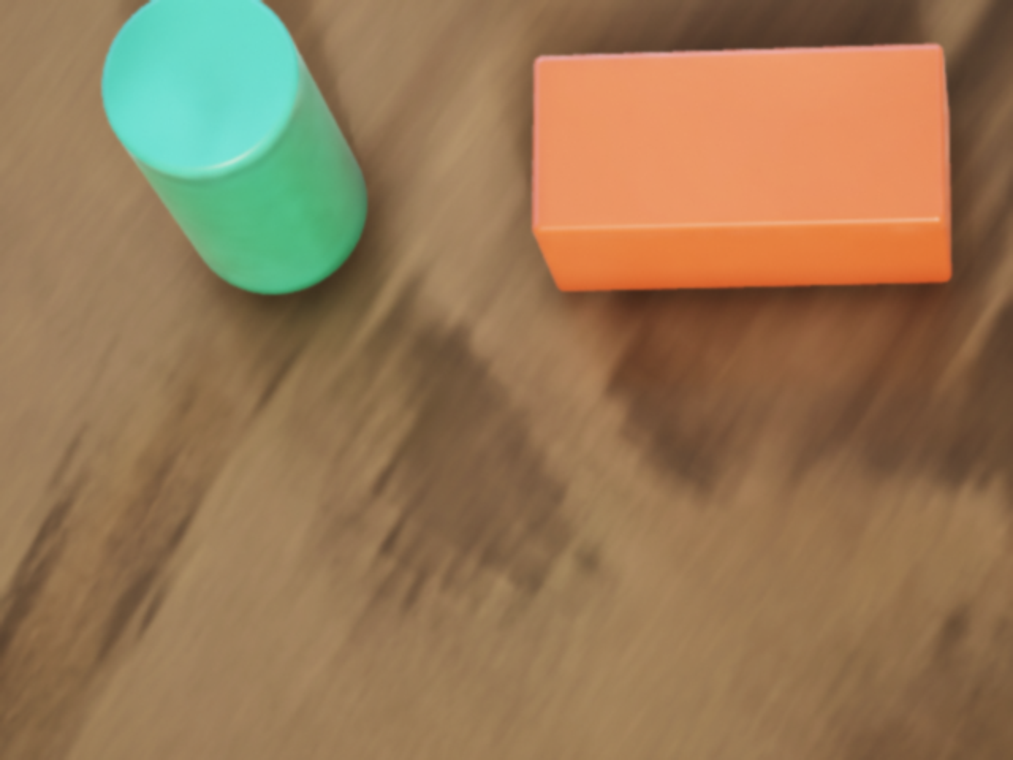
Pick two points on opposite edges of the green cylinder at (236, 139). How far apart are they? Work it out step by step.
Physical span ≈ 2.8 cm
Edge pixels: (156, 193), (316, 87)
Span in pixels = √((316 − 156)² + (193 − 87)²) = 192 px
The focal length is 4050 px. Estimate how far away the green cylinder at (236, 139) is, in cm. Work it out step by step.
Depth = focal length × physical span / span in pixels = 4050 × 2.8 / 192 = 59.1 cm
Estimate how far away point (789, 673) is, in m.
0.60
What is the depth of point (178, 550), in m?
0.62
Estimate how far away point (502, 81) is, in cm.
63.3
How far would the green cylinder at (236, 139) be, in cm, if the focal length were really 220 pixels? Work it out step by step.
Depth = focal length × physical span / span in pixels = 220 × 2.8 / 192 = 3.2 cm
